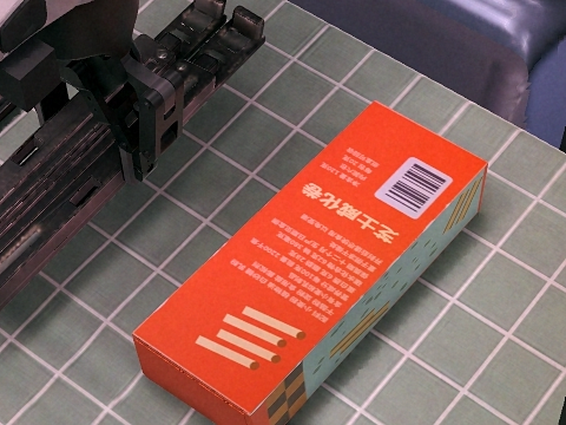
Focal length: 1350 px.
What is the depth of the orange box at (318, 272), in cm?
82.2
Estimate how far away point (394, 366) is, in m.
0.786
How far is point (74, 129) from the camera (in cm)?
83.1
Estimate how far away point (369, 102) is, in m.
0.900
